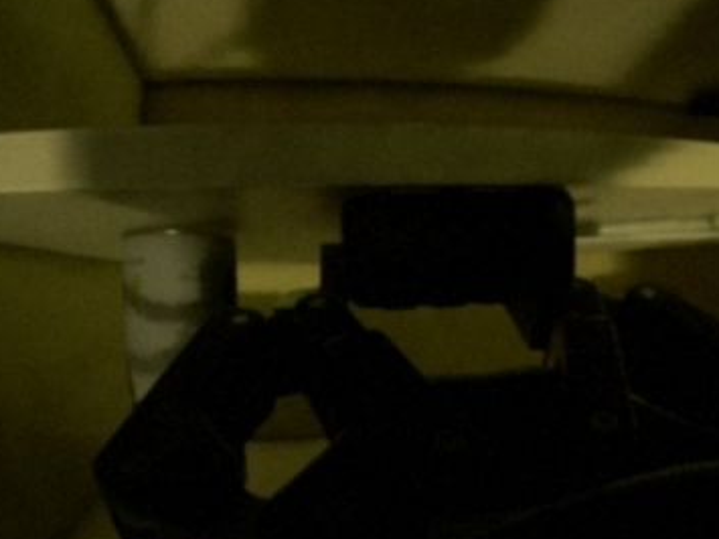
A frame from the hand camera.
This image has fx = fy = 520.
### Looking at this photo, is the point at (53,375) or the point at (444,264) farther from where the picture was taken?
point at (53,375)

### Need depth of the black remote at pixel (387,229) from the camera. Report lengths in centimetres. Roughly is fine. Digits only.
11

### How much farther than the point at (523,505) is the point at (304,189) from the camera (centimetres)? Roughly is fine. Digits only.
4

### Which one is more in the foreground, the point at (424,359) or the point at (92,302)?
point at (92,302)

